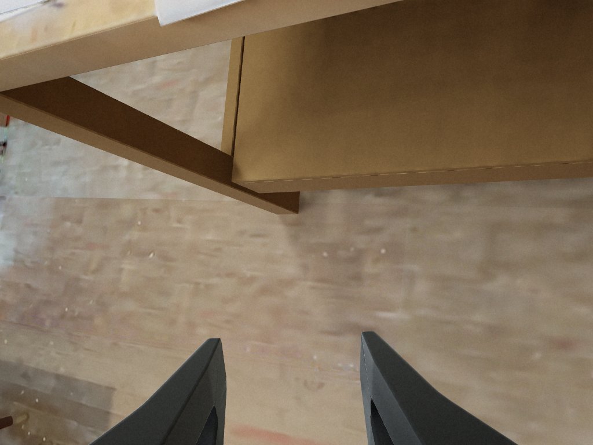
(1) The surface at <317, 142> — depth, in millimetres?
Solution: ~884 millimeters
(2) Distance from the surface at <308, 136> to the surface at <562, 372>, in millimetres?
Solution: ~609 millimeters
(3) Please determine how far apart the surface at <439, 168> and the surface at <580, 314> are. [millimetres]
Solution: ~390 millimeters
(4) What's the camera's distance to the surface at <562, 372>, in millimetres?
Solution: ~889 millimeters
